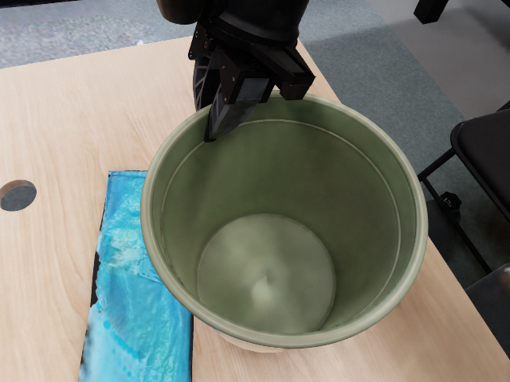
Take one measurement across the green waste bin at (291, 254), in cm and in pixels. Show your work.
Physical size ≈ 21.3 cm
Edges: (146, 251), (422, 190)
Apparent size = √((422 - 146)² + (251 - 190)²) = 283 px
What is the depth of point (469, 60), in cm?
176.7
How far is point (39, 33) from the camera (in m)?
1.589
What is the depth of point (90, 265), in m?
0.524
